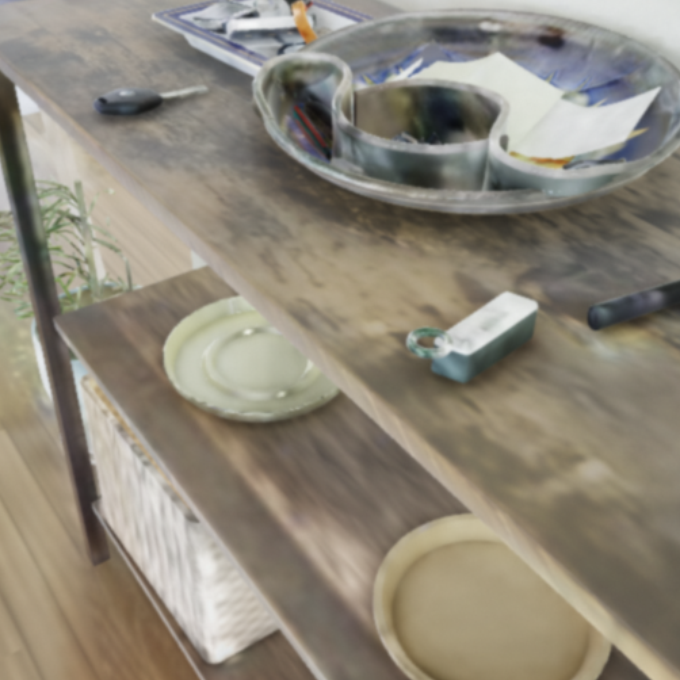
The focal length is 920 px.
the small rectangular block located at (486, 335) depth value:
42 cm
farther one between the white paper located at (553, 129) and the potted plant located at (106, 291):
The potted plant
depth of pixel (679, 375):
44 cm
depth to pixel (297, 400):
92 cm
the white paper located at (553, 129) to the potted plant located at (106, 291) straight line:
96 cm
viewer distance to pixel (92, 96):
69 cm
